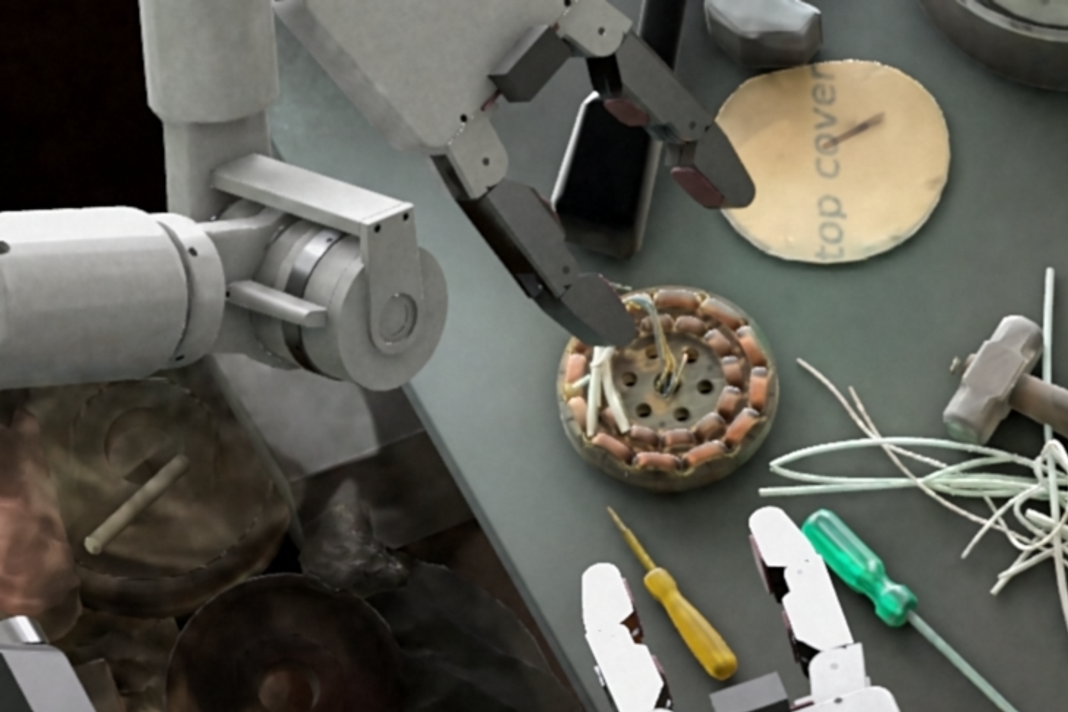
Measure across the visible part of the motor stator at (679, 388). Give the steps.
True span ≈ 13.4 cm
Opposite edges: (556, 388), (777, 388)
Apparent span = 777 - 556 = 221 px
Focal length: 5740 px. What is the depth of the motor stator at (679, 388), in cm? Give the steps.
Depth = focal length * true span / apparent span = 5740 * 13.4 / 221 = 348.0 cm
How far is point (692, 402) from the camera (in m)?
3.46
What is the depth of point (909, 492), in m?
3.44
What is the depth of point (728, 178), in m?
3.35
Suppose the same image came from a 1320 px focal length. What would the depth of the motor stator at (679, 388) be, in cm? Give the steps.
Depth = focal length * true span / apparent span = 1320 * 13.4 / 221 = 80.0 cm
